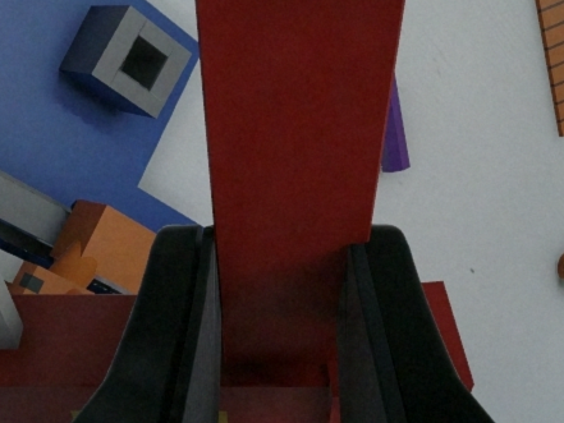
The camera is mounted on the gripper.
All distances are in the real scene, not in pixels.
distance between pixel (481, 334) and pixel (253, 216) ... 42.1 centimetres
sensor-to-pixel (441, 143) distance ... 44.1 centimetres
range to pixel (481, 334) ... 48.5 centimetres
